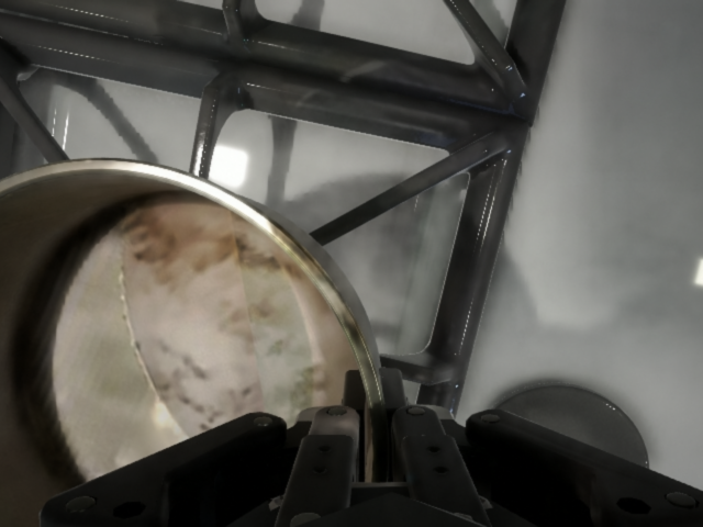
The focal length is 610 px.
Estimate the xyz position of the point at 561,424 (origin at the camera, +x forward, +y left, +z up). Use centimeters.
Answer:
(27.7, -9.5, -7.3)

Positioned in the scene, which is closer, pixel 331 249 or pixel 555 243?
pixel 555 243

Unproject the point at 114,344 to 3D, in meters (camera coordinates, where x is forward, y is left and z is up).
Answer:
(0.234, 0.089, -0.031)

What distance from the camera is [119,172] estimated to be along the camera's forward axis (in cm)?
16.7

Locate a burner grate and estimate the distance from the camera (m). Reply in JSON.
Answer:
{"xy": [183, 24], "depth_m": 0.275}

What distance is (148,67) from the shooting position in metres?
0.280

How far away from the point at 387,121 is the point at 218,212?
9.1cm

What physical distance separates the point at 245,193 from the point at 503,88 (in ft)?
0.465

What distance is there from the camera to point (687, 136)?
0.853 feet

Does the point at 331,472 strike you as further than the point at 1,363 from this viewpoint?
No

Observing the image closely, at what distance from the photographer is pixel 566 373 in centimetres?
28.2

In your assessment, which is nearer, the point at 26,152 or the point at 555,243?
the point at 555,243

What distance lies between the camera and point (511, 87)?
24.9 centimetres

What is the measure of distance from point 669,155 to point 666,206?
22 millimetres

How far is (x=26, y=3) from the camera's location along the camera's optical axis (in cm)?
28.6

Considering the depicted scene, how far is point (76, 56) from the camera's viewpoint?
286 millimetres

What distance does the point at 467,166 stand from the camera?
0.248 meters

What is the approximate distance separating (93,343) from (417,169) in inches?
6.60
